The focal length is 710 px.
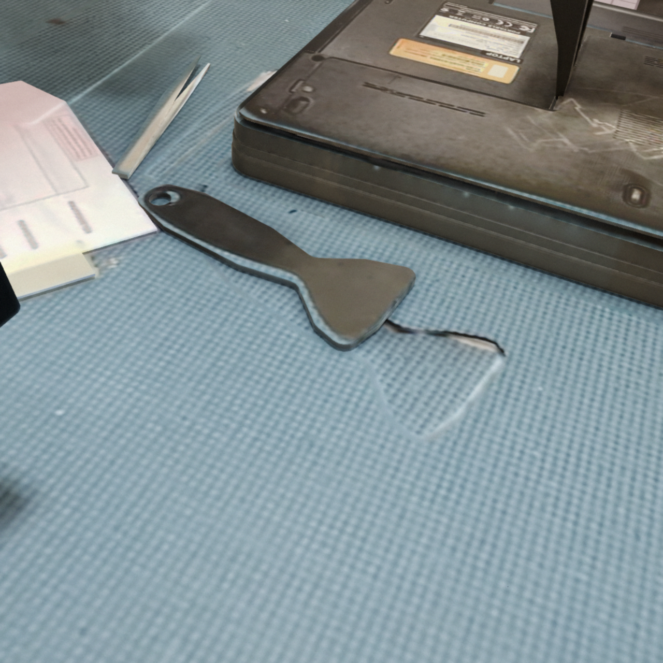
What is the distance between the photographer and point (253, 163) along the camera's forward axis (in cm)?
34.9

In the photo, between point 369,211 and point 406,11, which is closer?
point 369,211

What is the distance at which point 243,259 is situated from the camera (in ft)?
1.008

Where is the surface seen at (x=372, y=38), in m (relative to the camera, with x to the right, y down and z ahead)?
(0.023, -0.168, 0.407)

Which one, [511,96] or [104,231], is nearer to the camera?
[104,231]

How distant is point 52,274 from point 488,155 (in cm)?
19.7

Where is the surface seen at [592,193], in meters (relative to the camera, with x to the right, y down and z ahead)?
(0.112, -0.059, 0.305)

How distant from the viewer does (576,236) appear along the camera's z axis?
305 mm

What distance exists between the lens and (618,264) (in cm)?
30.5

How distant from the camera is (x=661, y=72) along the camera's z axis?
388mm

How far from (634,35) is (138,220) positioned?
0.326 m

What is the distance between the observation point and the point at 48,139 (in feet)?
1.194

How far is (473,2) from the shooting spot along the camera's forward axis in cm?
45.3

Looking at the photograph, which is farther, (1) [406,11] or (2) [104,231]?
(1) [406,11]

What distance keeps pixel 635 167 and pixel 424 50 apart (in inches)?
5.65

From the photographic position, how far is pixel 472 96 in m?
0.356

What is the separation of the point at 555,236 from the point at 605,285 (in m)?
0.032
